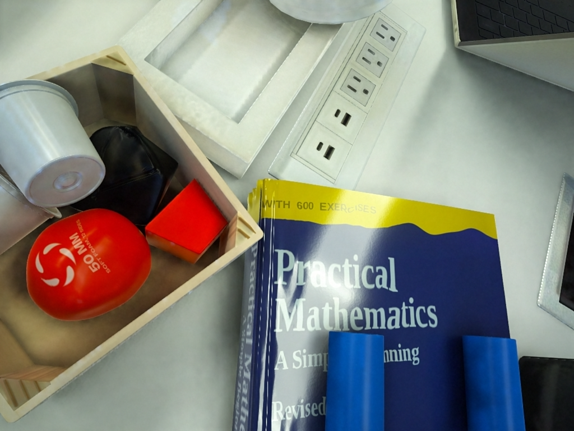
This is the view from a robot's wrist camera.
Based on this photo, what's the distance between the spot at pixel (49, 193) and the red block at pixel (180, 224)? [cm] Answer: 6.4 cm.
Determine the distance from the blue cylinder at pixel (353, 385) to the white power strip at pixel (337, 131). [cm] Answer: 20.1 cm.
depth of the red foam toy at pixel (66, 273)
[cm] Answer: 17.0 cm.
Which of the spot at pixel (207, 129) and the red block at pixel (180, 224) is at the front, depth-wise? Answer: The red block at pixel (180, 224).
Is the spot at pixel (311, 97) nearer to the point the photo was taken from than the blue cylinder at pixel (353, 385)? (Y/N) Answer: N.
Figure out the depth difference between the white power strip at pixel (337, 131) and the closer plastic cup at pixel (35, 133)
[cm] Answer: 14.3 cm.
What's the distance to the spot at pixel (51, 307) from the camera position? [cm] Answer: 17.6 cm.
